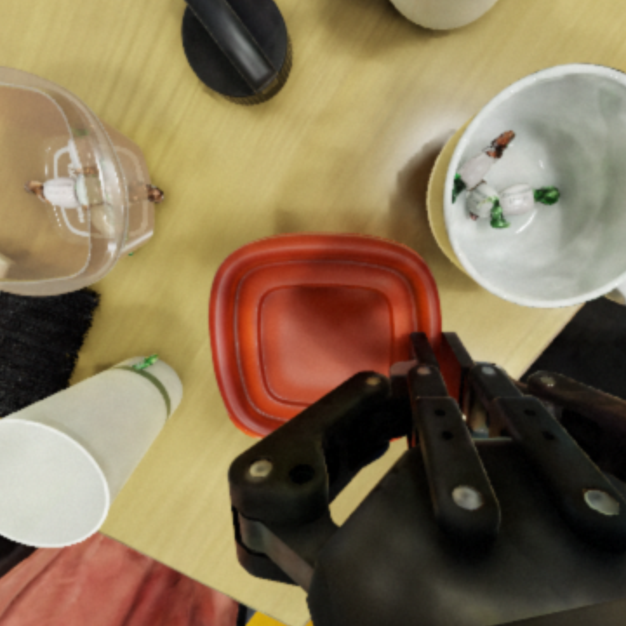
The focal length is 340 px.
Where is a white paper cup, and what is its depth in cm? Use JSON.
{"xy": [32, 454], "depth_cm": 23.3}
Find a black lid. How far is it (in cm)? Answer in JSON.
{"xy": [247, 58], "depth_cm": 18.6}
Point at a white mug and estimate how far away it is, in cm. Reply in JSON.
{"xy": [599, 244], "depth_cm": 21.4}
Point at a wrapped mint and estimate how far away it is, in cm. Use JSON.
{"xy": [59, 186], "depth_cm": 24.5}
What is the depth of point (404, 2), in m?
0.216
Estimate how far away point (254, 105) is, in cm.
24.7
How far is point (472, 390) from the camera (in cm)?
12.2
